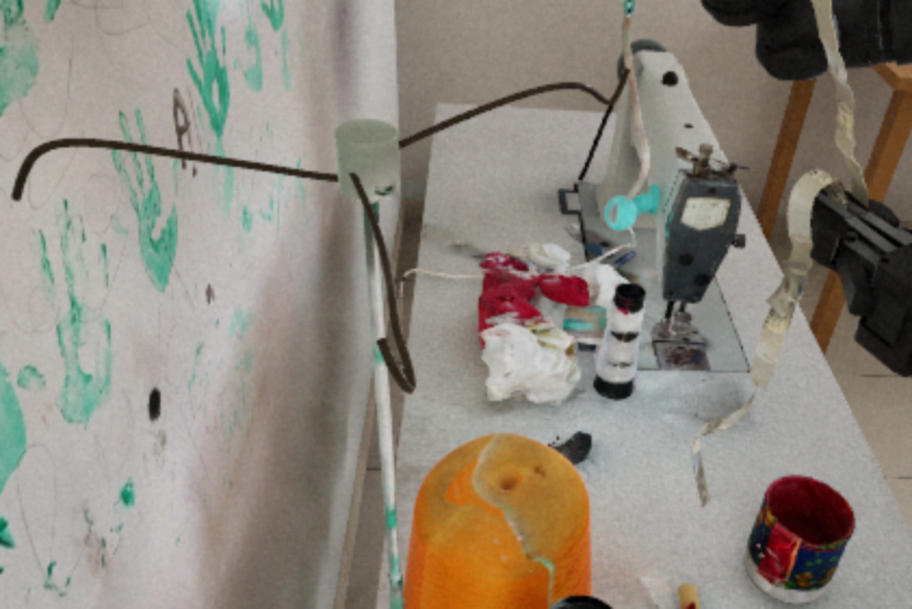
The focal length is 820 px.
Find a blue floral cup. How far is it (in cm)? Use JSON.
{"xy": [796, 558], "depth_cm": 71.2}
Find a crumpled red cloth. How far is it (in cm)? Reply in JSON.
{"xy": [505, 276], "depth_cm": 99.0}
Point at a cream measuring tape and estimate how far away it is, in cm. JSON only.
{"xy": [772, 339], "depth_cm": 54.2}
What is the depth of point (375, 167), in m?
0.27
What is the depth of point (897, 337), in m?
0.44
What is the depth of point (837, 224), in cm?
49.0
